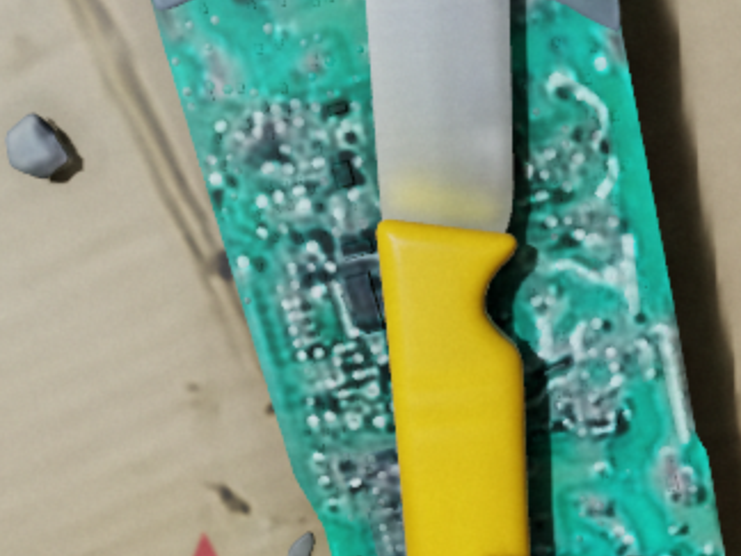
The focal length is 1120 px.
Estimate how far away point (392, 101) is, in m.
0.169
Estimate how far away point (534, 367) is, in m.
0.187
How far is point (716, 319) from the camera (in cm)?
21.5
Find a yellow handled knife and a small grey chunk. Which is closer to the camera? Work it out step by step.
Yellow handled knife: pixel (449, 165), depth: about 17.2 cm
Small grey chunk: pixel (42, 143), depth: about 20.1 cm
Comparison: 17.2 < 20.1
Closer: yellow handled knife
